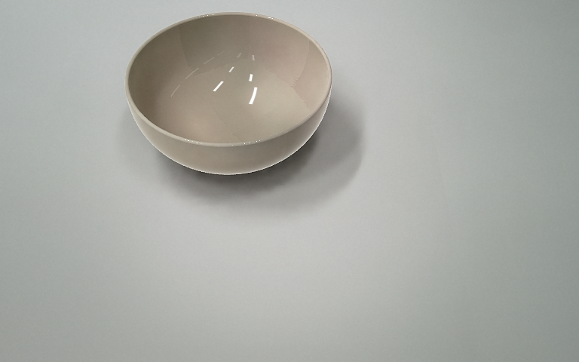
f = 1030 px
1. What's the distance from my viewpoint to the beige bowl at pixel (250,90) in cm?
82.1 centimeters
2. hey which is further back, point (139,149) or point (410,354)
point (139,149)
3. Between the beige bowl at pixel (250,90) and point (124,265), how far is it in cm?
18.8 centimeters
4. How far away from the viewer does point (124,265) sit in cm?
71.4 centimeters
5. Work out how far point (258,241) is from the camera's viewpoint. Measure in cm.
72.9 centimeters
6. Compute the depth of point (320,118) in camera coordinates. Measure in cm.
74.0 centimeters
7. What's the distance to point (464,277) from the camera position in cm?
70.6 centimeters
